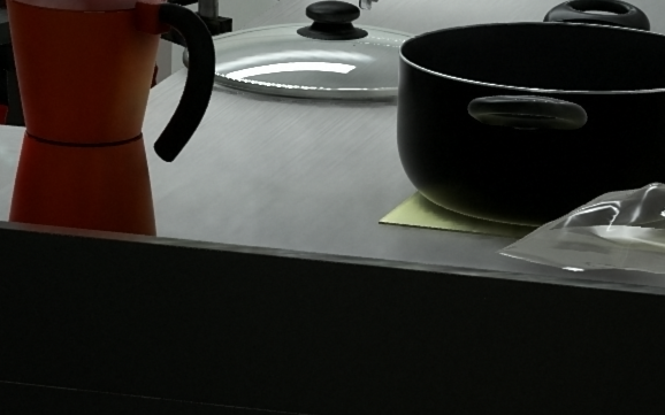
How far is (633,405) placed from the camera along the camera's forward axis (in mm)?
2500

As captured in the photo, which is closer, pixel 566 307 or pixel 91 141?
pixel 566 307

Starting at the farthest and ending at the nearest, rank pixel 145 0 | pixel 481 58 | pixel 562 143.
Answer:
pixel 481 58, pixel 562 143, pixel 145 0

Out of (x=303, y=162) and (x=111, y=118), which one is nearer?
(x=111, y=118)

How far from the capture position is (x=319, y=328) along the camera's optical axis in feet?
8.34

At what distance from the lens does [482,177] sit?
298.9 cm

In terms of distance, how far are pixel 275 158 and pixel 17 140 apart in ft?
0.66

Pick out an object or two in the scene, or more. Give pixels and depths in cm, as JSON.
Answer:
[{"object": "red moka pot", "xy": [98, 77], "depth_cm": 266.3}, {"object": "clear plastic bag", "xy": [633, 231], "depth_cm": 287.2}]

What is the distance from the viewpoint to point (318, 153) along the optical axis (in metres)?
3.22

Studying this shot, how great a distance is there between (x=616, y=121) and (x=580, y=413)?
494 mm

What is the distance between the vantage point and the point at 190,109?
2640 millimetres

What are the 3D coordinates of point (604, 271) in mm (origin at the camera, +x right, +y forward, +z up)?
(188, 2904, -44)

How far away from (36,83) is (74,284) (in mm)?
163

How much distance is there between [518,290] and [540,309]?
1.7 cm

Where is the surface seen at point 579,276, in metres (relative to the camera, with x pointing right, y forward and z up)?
(0.169, 2.890, -0.047)

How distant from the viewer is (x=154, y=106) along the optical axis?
335.3 centimetres

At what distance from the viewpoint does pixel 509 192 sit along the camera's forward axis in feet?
9.79

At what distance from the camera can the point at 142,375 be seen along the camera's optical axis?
8.458ft
